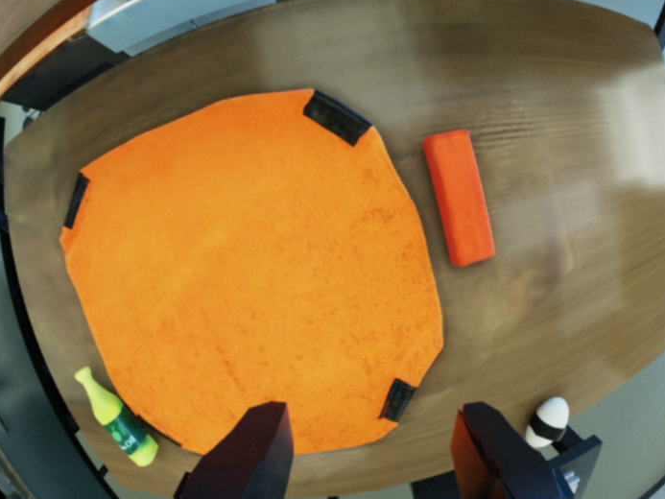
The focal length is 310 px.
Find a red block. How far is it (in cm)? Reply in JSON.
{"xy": [453, 154], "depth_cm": 18.6}
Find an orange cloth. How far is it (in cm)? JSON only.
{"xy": [297, 297], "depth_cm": 20.0}
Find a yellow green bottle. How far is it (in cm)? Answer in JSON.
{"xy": [118, 418], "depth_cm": 17.4}
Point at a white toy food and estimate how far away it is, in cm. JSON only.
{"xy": [540, 427], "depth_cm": 20.4}
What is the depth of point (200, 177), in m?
0.186
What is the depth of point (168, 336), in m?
0.194
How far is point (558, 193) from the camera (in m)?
0.212
